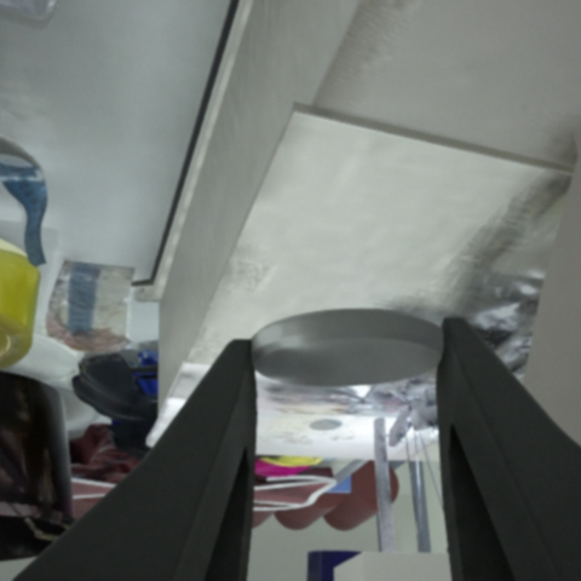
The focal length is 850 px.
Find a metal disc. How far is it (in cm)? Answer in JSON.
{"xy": [331, 344], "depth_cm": 11.1}
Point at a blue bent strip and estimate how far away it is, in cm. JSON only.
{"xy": [22, 185], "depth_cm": 40.8}
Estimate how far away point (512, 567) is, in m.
0.080
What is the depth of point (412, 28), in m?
0.201
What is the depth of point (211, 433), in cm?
9.2
